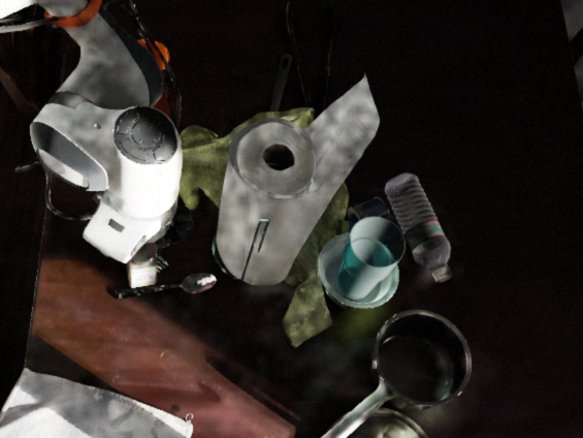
Is the camera more than 0.7 m away from the surface at <522, 284>? Return JSON.
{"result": true}
what is distance of the spoon located at <191, 286> to the camera
In m, please. Return JSON.
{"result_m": 1.40}
What is the true 3D distance from the teal cup located at <378, 237> to the surface at <493, 198>, in m? Return JSON.
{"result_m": 0.32}
Please compute the straight-line distance between the steel saucepan located at <407, 344> and the surface at <160, 354>. In m, please. Return JSON.
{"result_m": 0.40}
Give me the direct distance from the spoon located at <191, 286> to the clear plastic bottle located at <406, 186>. In m, please. Return JSON.
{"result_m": 0.40}
Estimate the camera's range to the paper towel roll located at <326, 154>. In m, please. Return JSON.
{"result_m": 1.40}
Checking: how far is the surface at <188, 87> from the paper towel roll located at <326, 154>, in m? Return JSON.
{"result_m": 0.33}
Say the depth of the steel saucepan located at <407, 344>. In m, please. Return JSON.
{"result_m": 1.41}
